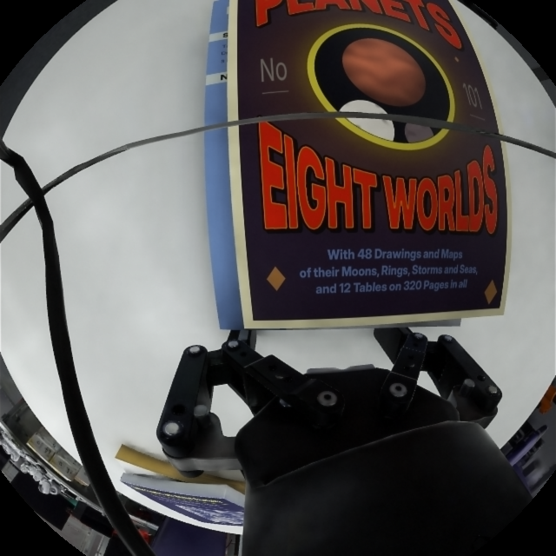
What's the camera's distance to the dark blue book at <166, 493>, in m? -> About 0.190m.
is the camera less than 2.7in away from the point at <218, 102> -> No.
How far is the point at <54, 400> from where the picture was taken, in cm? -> About 20.5cm.
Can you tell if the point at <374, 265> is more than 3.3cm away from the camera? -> Yes.
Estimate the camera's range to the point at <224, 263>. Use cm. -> About 11.4cm.
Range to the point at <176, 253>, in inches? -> About 5.6in.
